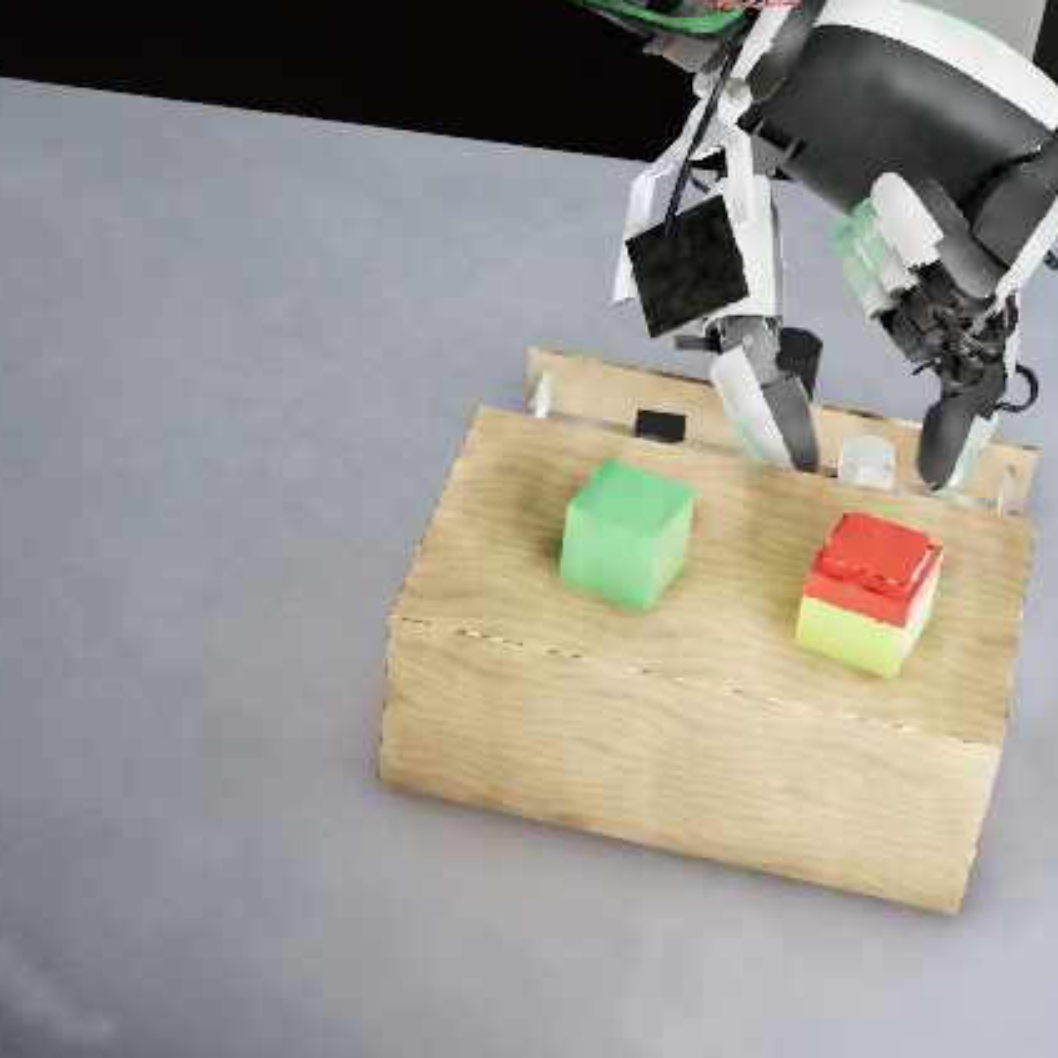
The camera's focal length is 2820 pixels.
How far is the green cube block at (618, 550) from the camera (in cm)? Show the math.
Real size ≈ 4.1 cm
Opposite edges: (600, 597), (650, 473)
Size in the image = √((650 - 600)² + (597 - 473)²) = 134 px
Depth = focal length × real size / size in the image = 2820 × 4.1 / 134 = 86.3 cm
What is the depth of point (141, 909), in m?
0.843
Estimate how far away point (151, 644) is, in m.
0.934
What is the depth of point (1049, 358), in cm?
109.6
